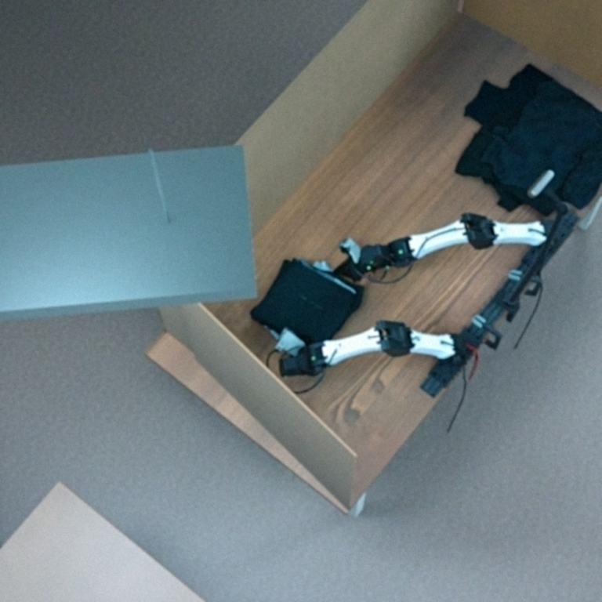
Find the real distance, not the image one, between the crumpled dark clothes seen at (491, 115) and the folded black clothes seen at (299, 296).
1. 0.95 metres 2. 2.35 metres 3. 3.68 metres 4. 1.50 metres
1
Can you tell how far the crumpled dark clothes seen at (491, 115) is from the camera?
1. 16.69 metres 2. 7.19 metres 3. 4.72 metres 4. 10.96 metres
3
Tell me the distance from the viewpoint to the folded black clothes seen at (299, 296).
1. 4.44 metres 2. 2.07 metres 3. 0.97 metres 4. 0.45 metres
1
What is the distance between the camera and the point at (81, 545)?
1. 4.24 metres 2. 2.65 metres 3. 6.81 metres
1
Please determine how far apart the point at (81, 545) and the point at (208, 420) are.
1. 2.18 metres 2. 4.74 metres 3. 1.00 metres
3
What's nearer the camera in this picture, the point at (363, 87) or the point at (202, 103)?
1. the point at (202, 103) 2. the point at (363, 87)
2
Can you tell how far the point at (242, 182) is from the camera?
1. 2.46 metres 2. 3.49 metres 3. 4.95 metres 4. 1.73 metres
1
